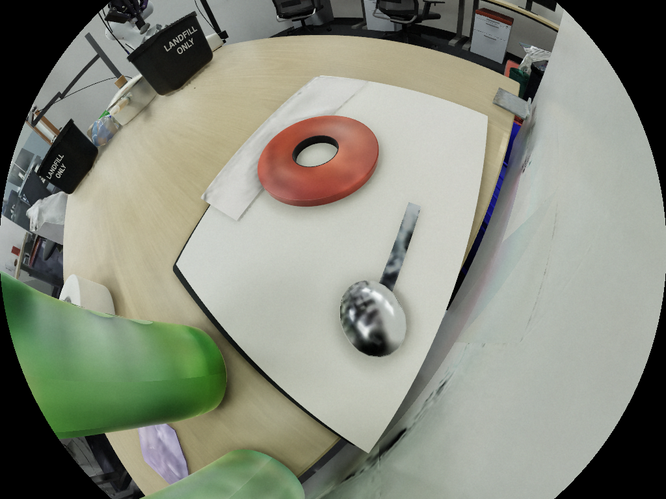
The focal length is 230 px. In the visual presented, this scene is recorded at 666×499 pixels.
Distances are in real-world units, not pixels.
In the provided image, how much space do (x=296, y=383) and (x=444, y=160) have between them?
0.186 meters

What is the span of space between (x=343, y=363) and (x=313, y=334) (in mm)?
24

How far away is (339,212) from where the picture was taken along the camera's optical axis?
152 millimetres

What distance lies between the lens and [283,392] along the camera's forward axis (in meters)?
0.118

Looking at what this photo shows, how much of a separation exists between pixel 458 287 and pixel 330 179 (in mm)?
842

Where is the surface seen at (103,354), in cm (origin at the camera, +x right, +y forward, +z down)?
(-9.2, 5.2, 4.2)

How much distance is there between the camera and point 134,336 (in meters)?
0.075

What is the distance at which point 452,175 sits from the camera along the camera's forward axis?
149 mm

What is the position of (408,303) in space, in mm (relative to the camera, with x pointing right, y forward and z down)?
(43, 123, 31)

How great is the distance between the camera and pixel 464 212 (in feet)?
0.450

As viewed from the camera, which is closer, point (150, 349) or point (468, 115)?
point (150, 349)

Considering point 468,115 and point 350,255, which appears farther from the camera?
point 468,115

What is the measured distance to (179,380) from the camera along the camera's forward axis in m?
0.087

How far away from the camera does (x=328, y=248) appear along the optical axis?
14.4cm

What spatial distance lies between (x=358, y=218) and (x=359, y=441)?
0.138m

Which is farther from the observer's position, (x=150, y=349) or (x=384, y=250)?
(x=384, y=250)

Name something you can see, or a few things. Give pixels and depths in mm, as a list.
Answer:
- red ring (338, 178): 152 mm
- black bin (163, 56): 272 mm
- white rectangular sheet (300, 337): 126 mm
- metal spoon (365, 308): 112 mm

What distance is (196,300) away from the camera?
0.494ft
